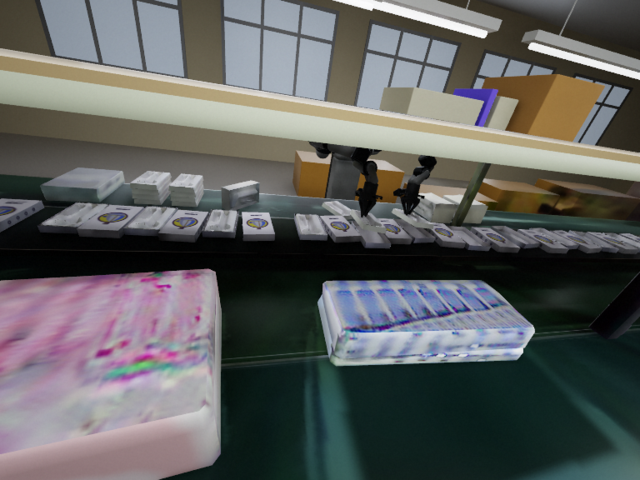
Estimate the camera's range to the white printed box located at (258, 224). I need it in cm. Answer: 96.9 cm from the camera.
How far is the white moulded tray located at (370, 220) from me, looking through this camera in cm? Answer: The depth is 106.0 cm.
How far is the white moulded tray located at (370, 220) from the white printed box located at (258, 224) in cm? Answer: Around 45.2 cm.
